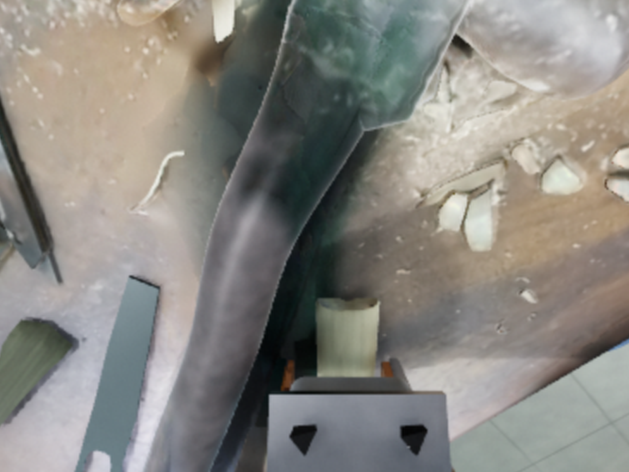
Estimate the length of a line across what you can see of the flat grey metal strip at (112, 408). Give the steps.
True size ≈ 2.0 cm
Opposite edges: (93, 403), (137, 415)
Size in the image = √((137 - 93)² + (415 - 403)²) = 46 px
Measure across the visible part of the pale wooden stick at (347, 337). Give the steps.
True size ≈ 2.4 cm
Opposite edges: (317, 337), (376, 337)
Size in the image = 376 - 317 = 59 px
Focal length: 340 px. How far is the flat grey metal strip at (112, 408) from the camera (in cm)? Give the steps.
Distance = focal length · true size / size in the image = 340 · 2.0 / 46 = 14.8 cm
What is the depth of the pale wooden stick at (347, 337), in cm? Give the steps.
Distance = focal length · true size / size in the image = 340 · 2.4 / 59 = 13.8 cm
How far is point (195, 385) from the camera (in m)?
0.119
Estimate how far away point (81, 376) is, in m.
0.154
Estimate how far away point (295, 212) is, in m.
0.099
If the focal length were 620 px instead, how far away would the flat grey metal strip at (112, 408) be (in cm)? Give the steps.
Distance = focal length · true size / size in the image = 620 · 2.0 / 46 = 27.0 cm
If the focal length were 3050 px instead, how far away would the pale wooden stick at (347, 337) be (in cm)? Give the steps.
Distance = focal length · true size / size in the image = 3050 · 2.4 / 59 = 124.1 cm
